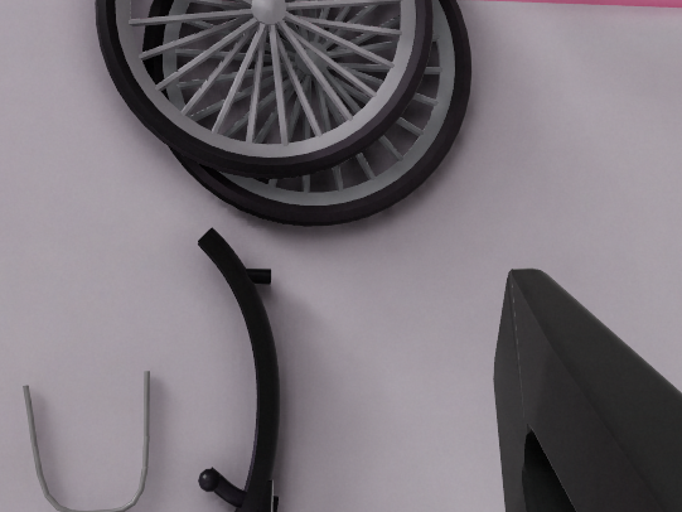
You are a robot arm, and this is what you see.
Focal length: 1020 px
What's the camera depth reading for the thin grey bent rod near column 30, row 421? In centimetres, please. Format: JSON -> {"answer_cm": 20.0}
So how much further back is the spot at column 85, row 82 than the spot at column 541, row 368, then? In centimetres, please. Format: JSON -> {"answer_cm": 12.9}
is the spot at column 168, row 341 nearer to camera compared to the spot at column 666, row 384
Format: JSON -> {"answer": false}
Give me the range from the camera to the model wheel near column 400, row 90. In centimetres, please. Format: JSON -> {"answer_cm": 21.0}
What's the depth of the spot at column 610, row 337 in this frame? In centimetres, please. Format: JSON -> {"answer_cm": 7.7}
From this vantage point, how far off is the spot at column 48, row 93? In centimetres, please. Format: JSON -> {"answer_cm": 20.7}
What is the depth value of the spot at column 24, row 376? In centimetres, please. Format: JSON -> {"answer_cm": 20.2}
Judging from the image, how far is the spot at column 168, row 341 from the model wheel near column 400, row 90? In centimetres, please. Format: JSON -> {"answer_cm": 7.0}
